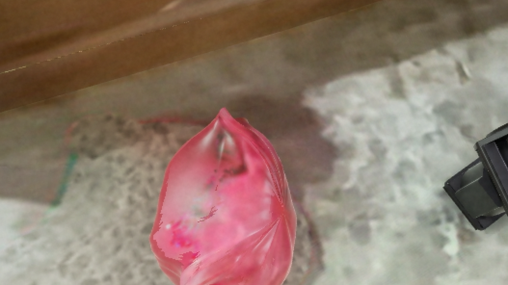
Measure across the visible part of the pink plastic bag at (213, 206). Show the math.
Real size ~ 14.3 cm
Edges: (164, 173), (291, 258)
Apparent size = sqrt((291 - 164)**2 + (258 - 173)**2) = 153 px
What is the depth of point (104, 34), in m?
0.551
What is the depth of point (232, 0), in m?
0.579
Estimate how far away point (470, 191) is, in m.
0.597
